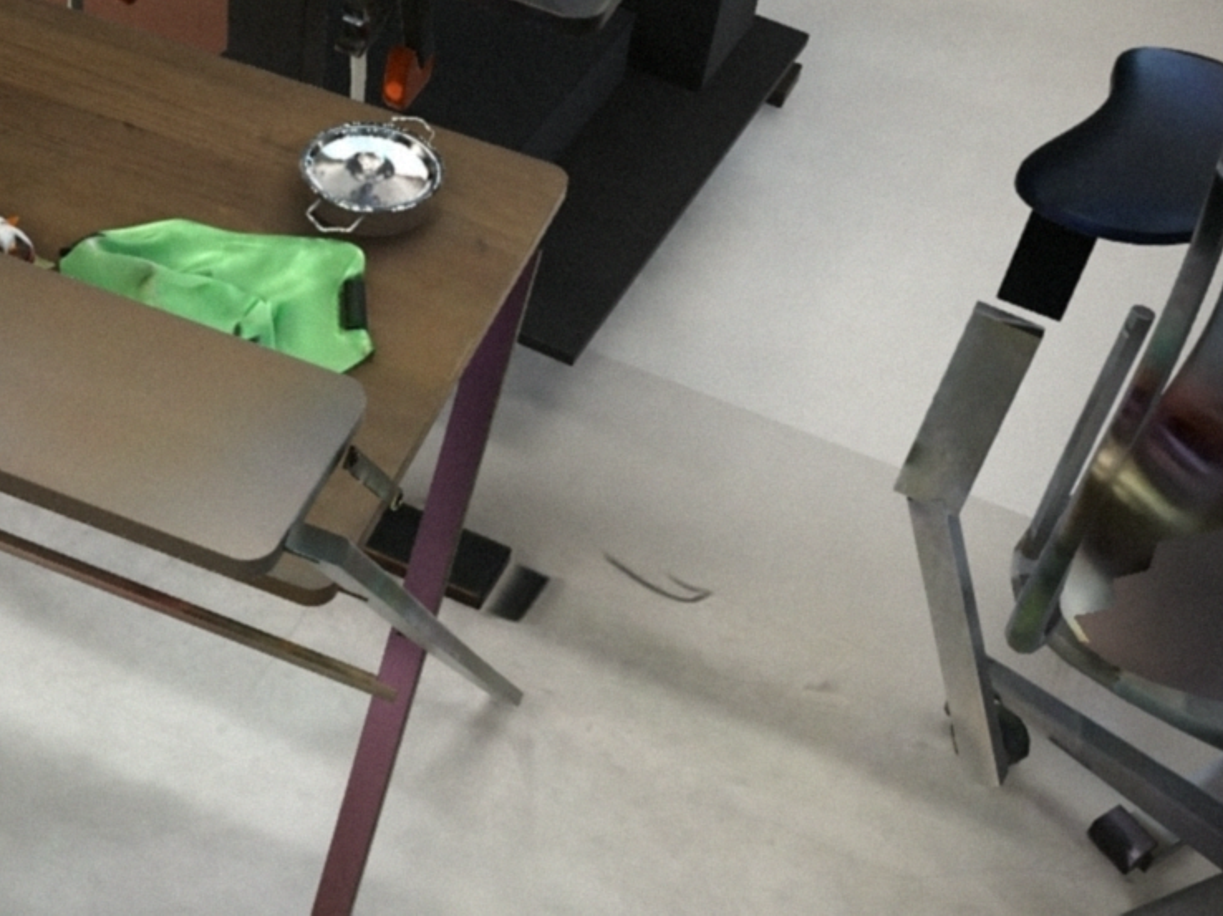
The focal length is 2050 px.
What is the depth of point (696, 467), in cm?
228.7
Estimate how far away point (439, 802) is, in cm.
193.4
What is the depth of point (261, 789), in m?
1.925
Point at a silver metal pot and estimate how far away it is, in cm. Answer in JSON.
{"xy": [352, 224], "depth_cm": 141.1}
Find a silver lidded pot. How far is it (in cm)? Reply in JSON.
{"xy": [391, 179], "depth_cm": 141.7}
